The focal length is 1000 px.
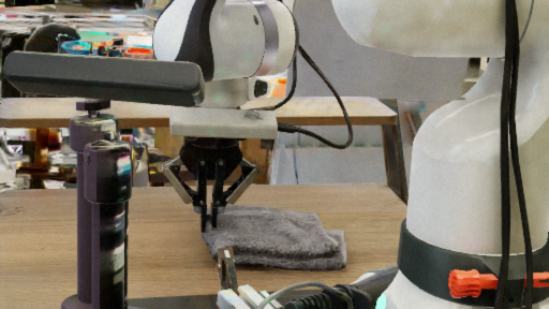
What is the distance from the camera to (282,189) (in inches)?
64.05

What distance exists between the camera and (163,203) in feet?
5.035

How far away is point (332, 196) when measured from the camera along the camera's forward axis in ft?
5.254

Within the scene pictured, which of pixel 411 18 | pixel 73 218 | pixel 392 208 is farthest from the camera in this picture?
pixel 392 208

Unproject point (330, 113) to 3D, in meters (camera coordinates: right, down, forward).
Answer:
(0.090, -0.066, 1.598)

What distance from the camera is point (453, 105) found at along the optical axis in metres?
0.763

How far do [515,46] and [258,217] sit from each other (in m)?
0.757

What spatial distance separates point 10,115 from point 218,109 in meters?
0.412

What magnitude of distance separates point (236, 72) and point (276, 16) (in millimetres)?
83

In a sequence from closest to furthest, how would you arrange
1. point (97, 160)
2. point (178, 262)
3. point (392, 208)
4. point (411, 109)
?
point (97, 160) < point (178, 262) < point (392, 208) < point (411, 109)

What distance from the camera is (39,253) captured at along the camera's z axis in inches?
51.95

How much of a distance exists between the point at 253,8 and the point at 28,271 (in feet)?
1.440

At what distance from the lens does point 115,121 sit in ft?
2.795

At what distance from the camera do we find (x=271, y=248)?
1291 mm

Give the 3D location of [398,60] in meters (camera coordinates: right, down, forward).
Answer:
(0.279, -0.211, 2.244)

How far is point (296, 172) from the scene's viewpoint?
234.0 cm

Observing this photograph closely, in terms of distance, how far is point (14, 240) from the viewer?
1359 millimetres

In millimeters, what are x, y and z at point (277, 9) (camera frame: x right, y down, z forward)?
(3, -175, 1197)

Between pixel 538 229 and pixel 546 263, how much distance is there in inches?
1.11

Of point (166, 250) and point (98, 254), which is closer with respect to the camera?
point (98, 254)

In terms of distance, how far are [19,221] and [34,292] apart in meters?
0.250

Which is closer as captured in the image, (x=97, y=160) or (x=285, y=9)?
(x=97, y=160)

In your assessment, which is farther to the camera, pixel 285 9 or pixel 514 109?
pixel 285 9
